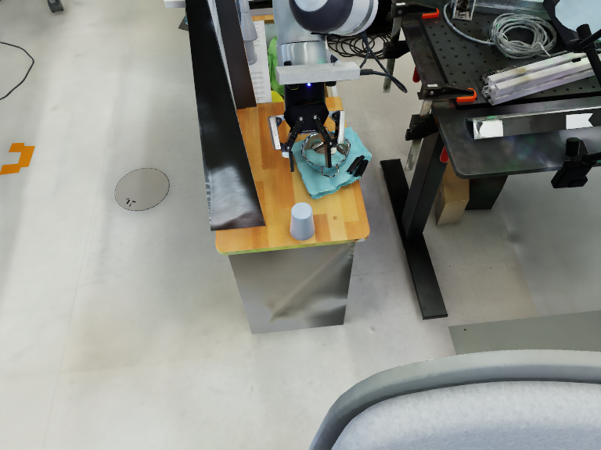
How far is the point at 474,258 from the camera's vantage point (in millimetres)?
1515

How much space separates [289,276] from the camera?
1.10 meters

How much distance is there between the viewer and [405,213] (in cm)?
149.1

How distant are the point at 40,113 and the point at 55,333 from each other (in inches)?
38.94

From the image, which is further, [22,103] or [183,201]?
[22,103]

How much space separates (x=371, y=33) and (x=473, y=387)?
2.05 meters

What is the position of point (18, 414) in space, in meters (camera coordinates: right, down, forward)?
(-0.766, 0.515, 1.285)

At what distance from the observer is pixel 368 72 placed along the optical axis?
0.78m

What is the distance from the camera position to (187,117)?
1.89 meters

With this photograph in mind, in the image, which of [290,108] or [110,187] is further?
[110,187]

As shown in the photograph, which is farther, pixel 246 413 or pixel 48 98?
pixel 48 98

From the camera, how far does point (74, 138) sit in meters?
1.84

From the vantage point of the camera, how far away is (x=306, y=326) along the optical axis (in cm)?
138.2

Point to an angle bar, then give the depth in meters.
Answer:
(498,126), 0.851 meters

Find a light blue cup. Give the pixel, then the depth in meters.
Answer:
(306, 229), 0.876 meters

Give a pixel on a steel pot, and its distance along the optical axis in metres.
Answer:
(344, 148), 1.005 metres

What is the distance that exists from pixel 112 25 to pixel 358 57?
1.17 m

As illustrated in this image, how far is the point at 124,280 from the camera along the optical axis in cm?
150.1

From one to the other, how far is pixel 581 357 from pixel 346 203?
64.2 cm

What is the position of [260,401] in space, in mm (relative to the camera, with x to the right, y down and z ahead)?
(-110, 483, 1289)
